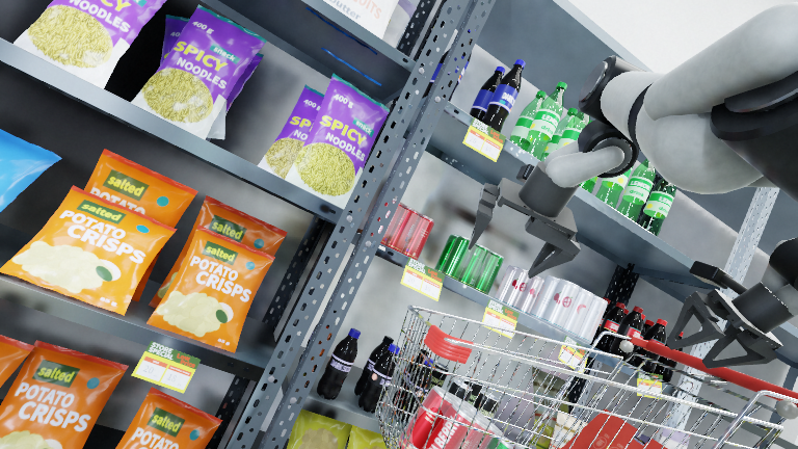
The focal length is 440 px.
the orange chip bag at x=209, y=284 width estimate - 170 mm
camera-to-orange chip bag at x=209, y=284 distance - 947 mm
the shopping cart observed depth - 1015 mm
